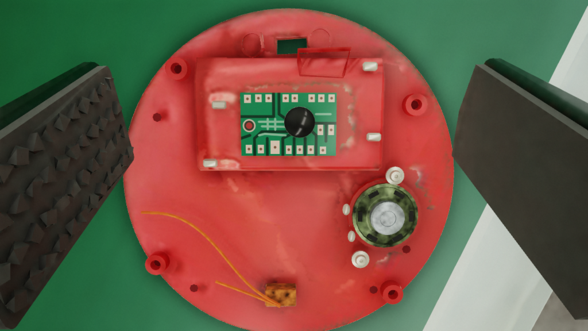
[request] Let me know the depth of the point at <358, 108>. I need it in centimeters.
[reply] The point at <358, 108> sits about 12.0 cm away.
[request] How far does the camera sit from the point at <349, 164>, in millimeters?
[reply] The depth is 123 mm.
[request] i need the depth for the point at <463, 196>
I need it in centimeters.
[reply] Approximately 14.4 cm.
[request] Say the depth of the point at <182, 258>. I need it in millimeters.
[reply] Close to 141 mm.
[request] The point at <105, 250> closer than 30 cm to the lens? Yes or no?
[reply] Yes
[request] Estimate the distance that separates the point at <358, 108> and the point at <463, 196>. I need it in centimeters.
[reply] About 6.1 cm, straight-line.
